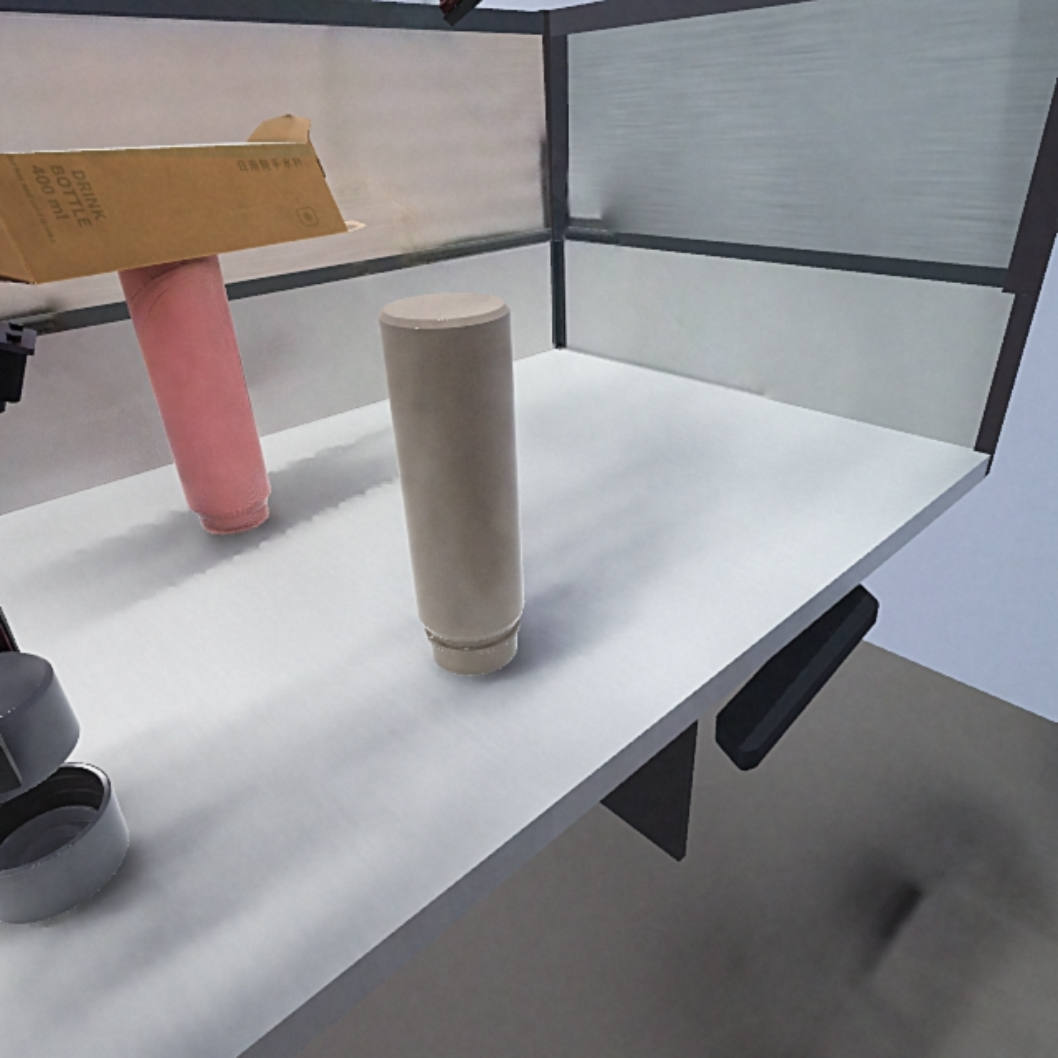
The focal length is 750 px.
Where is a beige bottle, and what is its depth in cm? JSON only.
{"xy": [455, 490], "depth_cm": 33.6}
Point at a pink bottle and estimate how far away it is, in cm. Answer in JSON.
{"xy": [212, 369], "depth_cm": 48.3}
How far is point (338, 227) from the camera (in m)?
0.518
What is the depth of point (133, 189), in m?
0.422
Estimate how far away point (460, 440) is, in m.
0.325
